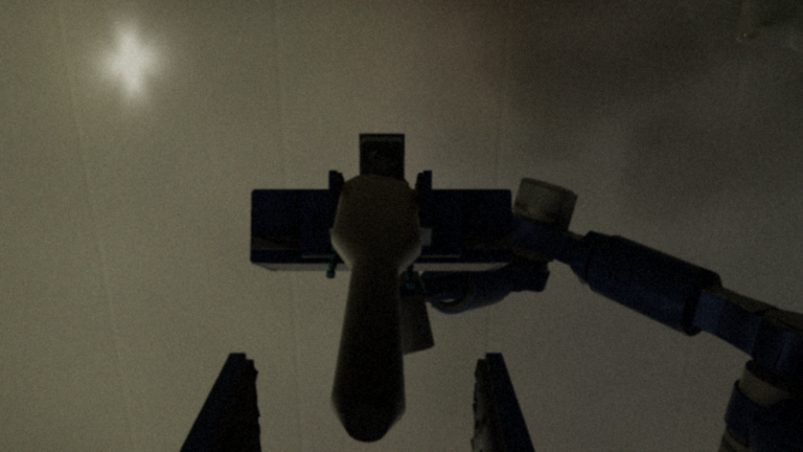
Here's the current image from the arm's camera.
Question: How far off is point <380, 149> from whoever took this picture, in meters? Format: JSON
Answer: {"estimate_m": 0.433}

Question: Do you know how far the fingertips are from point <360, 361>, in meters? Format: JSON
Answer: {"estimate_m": 0.013}

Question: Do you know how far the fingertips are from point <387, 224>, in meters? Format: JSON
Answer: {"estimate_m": 0.120}

